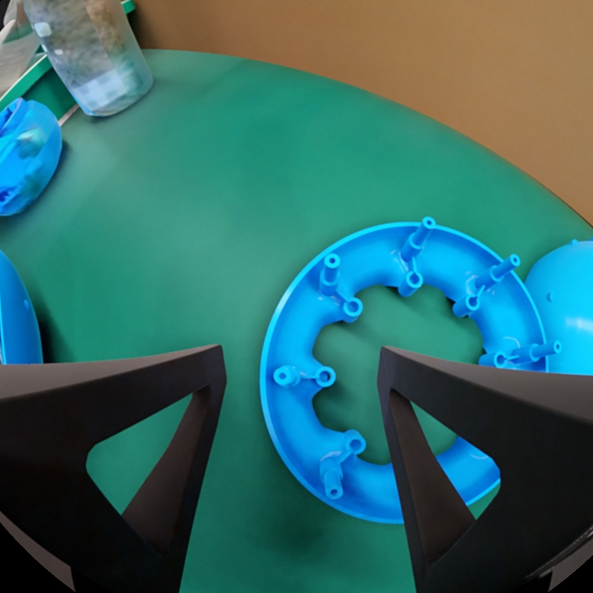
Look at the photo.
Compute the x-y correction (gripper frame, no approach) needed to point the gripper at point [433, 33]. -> Right 7.6 centimeters; up 15.9 centimeters
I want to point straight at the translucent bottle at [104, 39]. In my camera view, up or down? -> Up
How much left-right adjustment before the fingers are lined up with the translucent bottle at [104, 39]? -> Left 15.8 centimeters
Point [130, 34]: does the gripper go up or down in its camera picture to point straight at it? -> Up
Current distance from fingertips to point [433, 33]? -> 18.8 centimeters
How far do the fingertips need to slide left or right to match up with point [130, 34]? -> Left 15.2 centimeters
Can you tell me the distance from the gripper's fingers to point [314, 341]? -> 2.9 centimeters
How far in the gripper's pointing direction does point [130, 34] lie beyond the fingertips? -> 10.8 centimeters
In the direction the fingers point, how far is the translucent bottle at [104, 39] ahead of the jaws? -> 8.2 centimeters
